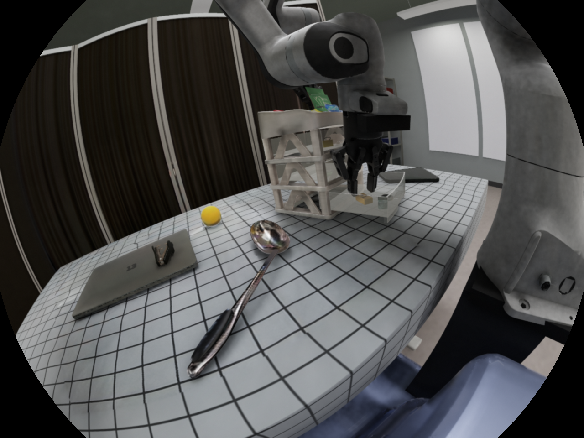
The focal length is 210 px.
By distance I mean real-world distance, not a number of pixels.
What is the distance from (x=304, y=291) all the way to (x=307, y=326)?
0.178 ft

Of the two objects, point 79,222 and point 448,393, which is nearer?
point 448,393

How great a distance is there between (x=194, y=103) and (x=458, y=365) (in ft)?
4.07

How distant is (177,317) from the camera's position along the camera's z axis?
22.2 cm

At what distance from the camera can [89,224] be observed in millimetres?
633

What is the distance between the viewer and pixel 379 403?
0.31 meters

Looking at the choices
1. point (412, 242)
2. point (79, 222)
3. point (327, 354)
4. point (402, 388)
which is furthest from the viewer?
point (79, 222)

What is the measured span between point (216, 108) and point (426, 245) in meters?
1.03

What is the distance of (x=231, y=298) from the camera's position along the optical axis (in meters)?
0.25

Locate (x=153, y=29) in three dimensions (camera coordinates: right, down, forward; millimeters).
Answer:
(-675, -927, 538)

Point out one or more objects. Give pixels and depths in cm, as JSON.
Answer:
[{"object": "silver serving spoon", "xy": [211, 342], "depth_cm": 16.7}, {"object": "yellow ball", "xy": [214, 218], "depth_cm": 47.7}, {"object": "gray laptop", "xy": [108, 290], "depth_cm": 26.2}]

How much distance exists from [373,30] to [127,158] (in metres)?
1.01

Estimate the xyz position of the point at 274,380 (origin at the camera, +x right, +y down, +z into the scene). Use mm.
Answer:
(-15, 140, 140)

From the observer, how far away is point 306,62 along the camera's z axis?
0.690ft

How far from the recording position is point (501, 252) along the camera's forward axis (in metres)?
0.14

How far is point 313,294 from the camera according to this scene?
0.772 ft

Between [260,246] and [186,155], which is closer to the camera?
[260,246]

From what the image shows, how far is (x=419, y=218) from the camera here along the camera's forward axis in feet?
1.14
